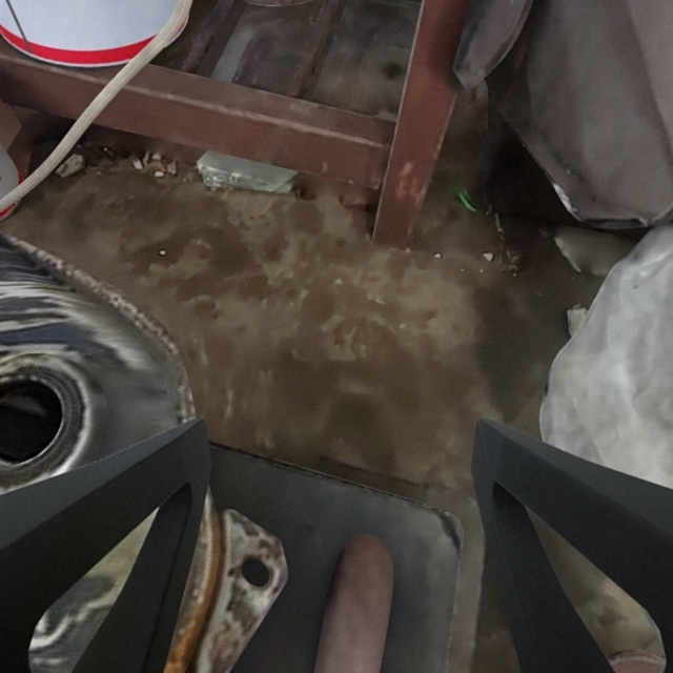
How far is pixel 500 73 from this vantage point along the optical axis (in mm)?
404

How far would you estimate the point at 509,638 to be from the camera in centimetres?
45.7

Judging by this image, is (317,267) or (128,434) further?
(317,267)

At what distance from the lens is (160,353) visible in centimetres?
28.2

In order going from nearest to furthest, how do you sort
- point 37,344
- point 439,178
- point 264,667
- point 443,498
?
1. point 37,344
2. point 264,667
3. point 443,498
4. point 439,178

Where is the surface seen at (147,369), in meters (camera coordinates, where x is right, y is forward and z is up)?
(-0.102, 0.268, -0.018)

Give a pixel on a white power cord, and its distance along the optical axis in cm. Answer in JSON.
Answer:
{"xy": [142, 60], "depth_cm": 32.0}

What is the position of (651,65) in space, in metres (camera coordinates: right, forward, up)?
(0.187, 0.293, 0.161)

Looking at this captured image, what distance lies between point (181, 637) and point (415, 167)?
1.442ft

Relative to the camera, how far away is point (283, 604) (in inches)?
11.38

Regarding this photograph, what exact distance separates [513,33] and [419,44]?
7.6 centimetres

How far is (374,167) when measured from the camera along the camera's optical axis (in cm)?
52.4

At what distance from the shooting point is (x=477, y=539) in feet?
1.609

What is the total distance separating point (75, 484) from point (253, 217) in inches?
23.34

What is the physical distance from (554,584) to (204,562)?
196mm

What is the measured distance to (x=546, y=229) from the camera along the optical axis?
66.4 cm

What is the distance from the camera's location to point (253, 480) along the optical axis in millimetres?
317

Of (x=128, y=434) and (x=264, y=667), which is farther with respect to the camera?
(x=264, y=667)
